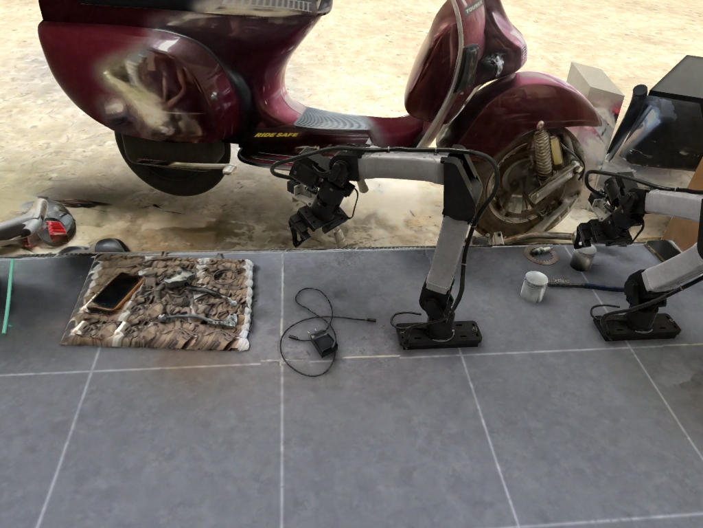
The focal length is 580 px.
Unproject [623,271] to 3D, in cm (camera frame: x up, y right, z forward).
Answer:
(-2.0, 77.1, 163.0)

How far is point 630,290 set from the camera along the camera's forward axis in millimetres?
1367

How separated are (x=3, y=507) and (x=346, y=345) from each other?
73.4 cm

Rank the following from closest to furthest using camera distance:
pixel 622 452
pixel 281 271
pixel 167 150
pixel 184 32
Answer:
pixel 622 452
pixel 281 271
pixel 184 32
pixel 167 150

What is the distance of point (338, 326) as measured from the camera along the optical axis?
141.1cm

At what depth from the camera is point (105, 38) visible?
67.04 inches

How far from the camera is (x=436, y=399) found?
124.7cm

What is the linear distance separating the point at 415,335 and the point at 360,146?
46.4 centimetres

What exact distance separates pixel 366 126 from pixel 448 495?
46.90 inches

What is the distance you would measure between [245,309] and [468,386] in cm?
56.3

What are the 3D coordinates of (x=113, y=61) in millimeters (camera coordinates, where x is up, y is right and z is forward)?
(595, -700, 1693)

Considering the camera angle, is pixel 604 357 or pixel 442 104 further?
pixel 442 104

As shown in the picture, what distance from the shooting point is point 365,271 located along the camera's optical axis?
5.206 feet

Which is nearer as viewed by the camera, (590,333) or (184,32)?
(590,333)

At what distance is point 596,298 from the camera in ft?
5.031

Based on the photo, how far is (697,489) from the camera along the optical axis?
109.5 cm

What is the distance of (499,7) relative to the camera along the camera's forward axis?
157.9 cm
